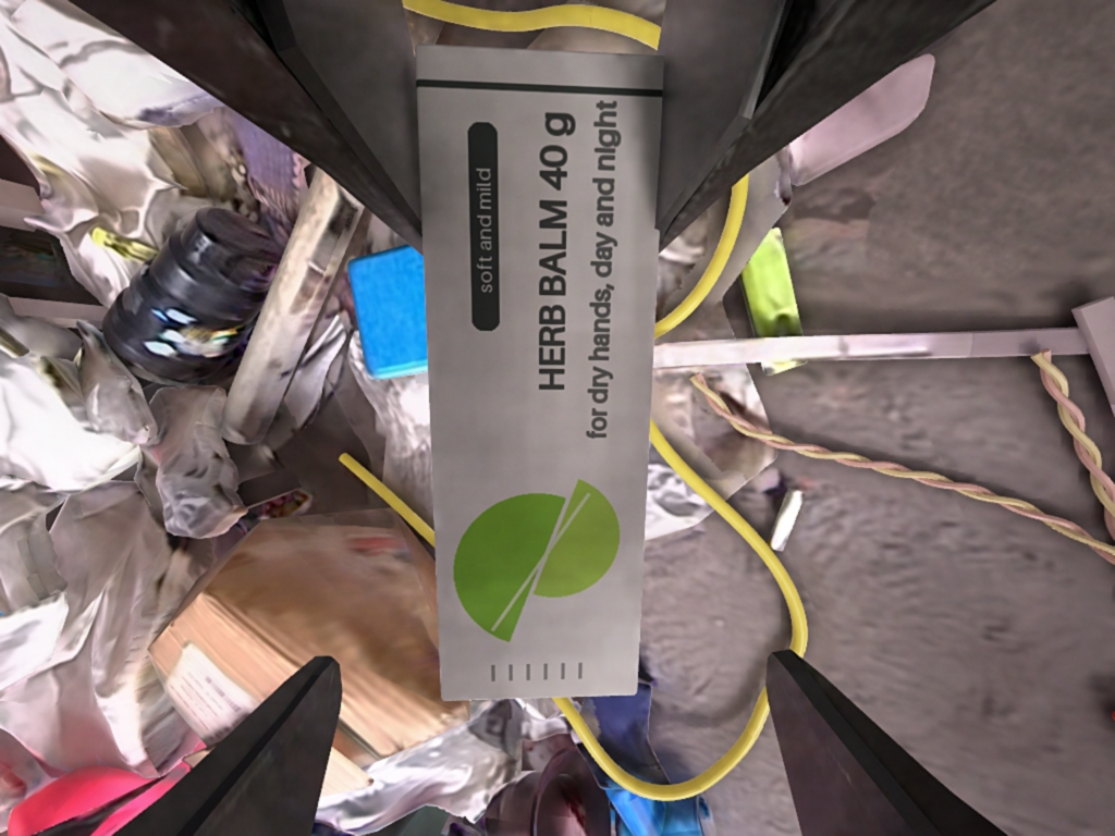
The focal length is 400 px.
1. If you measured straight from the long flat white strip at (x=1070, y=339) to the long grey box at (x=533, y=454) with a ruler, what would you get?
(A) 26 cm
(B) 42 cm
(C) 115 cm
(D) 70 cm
A
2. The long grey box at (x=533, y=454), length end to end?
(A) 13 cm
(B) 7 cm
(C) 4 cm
A
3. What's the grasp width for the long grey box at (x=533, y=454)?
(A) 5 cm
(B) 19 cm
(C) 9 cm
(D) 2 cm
A
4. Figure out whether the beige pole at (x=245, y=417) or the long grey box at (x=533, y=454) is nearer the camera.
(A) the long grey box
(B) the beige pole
A
